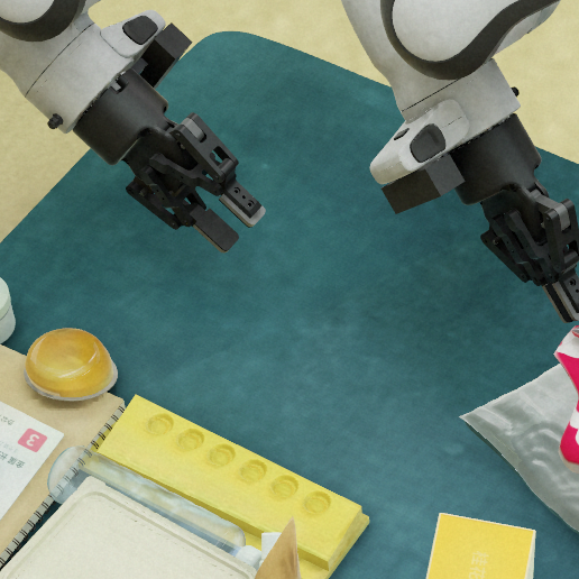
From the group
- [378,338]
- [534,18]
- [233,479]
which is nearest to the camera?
[534,18]

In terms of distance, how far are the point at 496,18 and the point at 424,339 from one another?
40.0 cm

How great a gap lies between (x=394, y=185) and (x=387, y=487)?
25.5 cm

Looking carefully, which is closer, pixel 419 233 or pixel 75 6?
pixel 75 6

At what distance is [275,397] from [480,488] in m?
0.202

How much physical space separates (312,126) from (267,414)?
0.352 m

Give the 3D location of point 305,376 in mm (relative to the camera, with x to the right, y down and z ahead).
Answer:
(14, 77, 1781)

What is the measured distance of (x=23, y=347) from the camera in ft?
5.978

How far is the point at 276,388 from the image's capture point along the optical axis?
1774mm

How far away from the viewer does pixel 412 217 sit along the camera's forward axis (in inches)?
74.61

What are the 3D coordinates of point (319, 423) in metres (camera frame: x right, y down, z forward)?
(0.026, 0.116, 1.747)

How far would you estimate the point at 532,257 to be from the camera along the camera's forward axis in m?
1.654

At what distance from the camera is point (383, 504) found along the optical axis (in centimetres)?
168.8

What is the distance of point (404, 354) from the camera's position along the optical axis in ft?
5.873

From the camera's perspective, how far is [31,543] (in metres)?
1.617

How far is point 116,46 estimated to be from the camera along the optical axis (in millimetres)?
1725

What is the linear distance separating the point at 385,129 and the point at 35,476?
0.511 m

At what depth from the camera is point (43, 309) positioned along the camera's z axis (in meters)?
1.850

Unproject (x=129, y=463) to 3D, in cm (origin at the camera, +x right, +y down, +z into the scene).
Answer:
(-13.4, 14.7, 170.3)

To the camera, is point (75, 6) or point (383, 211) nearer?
point (75, 6)

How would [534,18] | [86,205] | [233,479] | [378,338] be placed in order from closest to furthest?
[534,18] → [233,479] → [378,338] → [86,205]

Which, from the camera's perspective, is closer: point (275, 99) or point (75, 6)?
point (75, 6)

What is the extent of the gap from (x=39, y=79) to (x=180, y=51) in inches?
4.89
